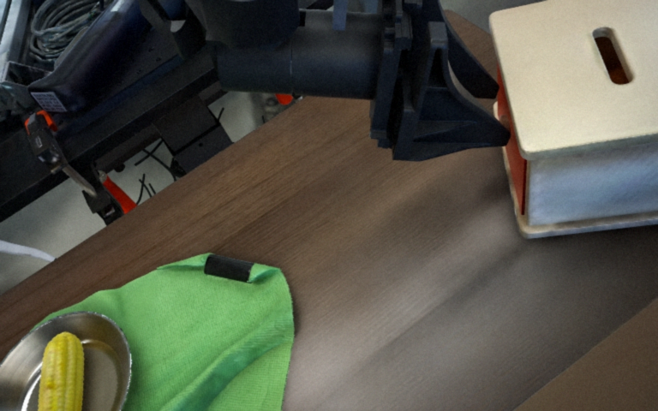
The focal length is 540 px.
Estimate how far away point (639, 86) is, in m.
0.354
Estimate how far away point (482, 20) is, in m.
1.601
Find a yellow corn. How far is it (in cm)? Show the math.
Location: (67, 385)
Endpoints: (41, 370), (83, 372)
Apparent size = √((83 − 41)² + (372 − 370)²) = 42 px
Physical size ≈ 3.3 cm
Depth = focal length × physical size / apparent size = 540 × 3.3 / 42 = 42.4 cm
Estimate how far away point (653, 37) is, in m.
0.374
